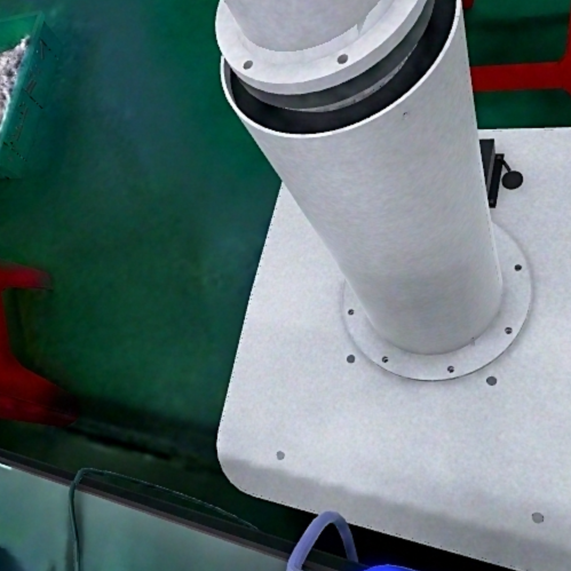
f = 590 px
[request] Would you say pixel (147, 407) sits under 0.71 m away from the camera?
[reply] No.
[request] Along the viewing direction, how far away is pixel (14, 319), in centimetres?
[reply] 154.0 cm.
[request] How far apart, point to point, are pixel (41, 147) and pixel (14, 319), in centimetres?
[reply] 54.4 cm.
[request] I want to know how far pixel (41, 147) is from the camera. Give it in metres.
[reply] 1.749 m.
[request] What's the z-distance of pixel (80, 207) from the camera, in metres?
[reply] 1.600 m.
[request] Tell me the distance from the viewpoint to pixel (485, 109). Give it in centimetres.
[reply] 127.3 cm.
